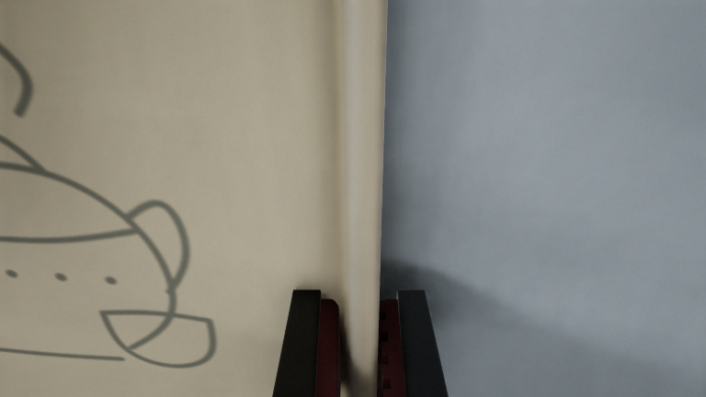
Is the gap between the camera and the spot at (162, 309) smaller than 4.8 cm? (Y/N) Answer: N
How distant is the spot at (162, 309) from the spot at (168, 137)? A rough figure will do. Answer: around 4 cm
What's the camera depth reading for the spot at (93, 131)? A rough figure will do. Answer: around 8 cm
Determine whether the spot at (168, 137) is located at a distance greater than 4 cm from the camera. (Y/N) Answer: Y
